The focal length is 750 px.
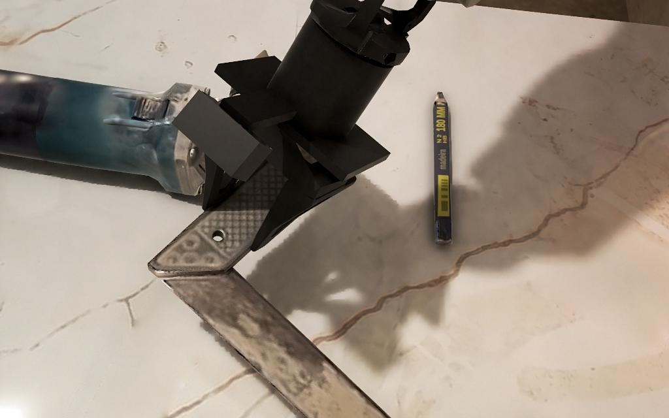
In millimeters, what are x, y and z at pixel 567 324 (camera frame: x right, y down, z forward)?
(179, 89, 578)

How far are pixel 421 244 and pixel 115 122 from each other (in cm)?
25.1

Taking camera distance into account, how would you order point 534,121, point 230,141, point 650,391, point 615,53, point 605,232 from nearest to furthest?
1. point 230,141
2. point 650,391
3. point 605,232
4. point 534,121
5. point 615,53

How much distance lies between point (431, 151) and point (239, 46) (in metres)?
0.197

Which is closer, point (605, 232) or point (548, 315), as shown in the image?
point (548, 315)

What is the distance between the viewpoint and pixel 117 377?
1.718 feet

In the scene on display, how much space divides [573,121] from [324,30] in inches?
13.33

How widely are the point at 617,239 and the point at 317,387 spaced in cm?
29.9

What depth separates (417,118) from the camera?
2.152 feet

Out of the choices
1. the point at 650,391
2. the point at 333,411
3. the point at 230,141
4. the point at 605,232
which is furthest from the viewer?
the point at 605,232

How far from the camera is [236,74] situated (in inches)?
17.40

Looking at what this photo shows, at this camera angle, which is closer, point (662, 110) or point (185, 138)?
point (185, 138)

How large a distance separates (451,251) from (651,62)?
29.6 cm

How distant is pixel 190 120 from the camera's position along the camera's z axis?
37.4 centimetres

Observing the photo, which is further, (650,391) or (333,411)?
(650,391)

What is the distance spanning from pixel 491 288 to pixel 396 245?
8.1 centimetres

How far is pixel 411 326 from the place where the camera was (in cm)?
56.4

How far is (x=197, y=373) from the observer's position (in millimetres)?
531

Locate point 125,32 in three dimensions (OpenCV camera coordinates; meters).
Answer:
(-0.186, -0.157, 0.667)

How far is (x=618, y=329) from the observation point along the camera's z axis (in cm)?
58.0

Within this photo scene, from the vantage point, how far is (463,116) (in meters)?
0.662

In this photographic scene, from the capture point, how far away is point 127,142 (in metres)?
0.551

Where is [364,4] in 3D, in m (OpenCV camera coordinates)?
(0.015, -0.103, 0.379)
